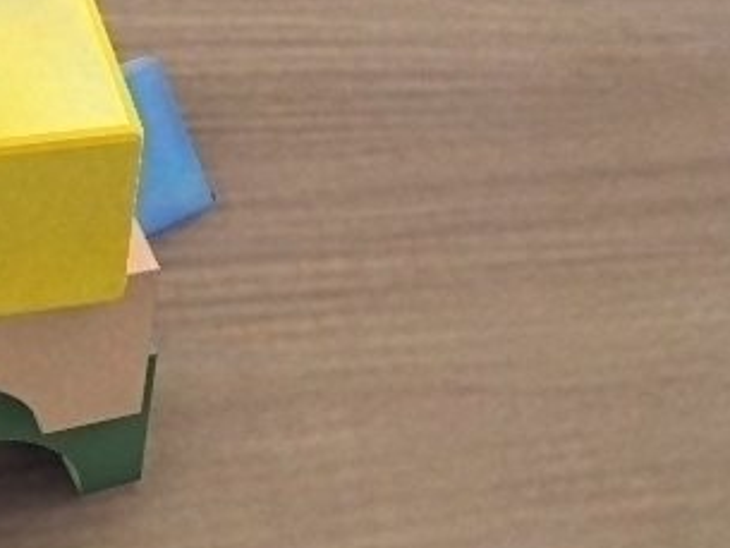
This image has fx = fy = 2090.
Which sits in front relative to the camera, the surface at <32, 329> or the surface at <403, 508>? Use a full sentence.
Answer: Of the surface at <32, 329> and the surface at <403, 508>, the one in front from the camera's view is the surface at <32, 329>.
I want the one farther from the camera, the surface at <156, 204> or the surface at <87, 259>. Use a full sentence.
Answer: Comparing how far the surface at <156, 204> and the surface at <87, 259> are from the camera, the farther is the surface at <156, 204>.
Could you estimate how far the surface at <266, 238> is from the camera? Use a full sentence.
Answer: The camera sees the surface at <266, 238> at a depth of 36.8 cm.
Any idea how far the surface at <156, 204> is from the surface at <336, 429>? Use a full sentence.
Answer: distance from the surface at <156, 204> to the surface at <336, 429> is roughly 5.4 cm
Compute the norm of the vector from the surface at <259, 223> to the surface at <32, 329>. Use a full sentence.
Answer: The distance from the surface at <259, 223> to the surface at <32, 329> is 10.1 cm.
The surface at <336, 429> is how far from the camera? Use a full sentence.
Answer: The surface at <336, 429> sits 33.9 cm from the camera.
